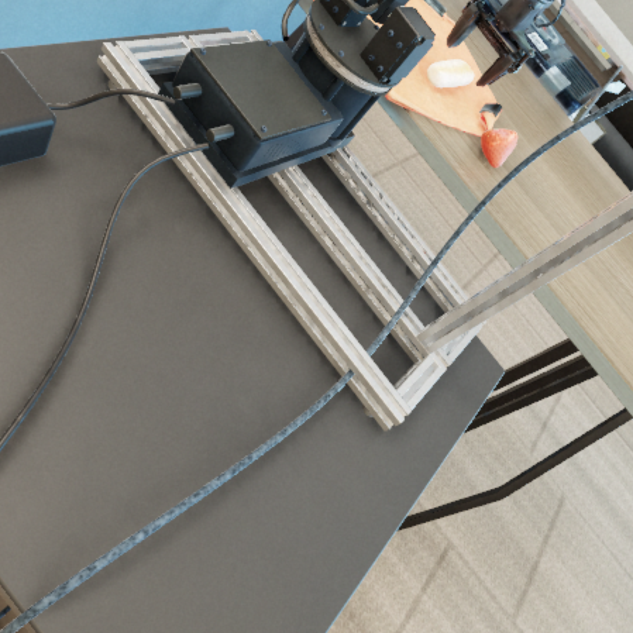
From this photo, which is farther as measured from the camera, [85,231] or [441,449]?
[441,449]

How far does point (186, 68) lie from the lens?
1.412 feet

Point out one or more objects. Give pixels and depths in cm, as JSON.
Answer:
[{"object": "red strawberry", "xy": [499, 140], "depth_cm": 68.6}, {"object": "elongated cream-colored food", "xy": [451, 74], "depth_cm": 71.6}]

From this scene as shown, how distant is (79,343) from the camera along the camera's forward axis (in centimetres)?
35.1

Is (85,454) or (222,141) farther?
(222,141)

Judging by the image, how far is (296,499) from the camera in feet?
1.269

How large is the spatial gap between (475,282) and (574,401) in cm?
54.4

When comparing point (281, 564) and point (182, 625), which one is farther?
point (281, 564)

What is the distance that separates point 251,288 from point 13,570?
25.6cm

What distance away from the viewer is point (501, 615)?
1.395 metres

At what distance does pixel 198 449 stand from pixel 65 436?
8.2 centimetres

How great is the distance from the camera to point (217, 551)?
338 millimetres

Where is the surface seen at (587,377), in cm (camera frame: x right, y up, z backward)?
(51.1, -11.6, -111.2)

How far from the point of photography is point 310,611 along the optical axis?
13.92 inches

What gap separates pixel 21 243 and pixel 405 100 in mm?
449

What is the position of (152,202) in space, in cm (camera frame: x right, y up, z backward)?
(-12.7, 8.8, -44.1)

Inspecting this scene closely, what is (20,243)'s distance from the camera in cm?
36.1

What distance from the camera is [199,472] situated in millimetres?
355
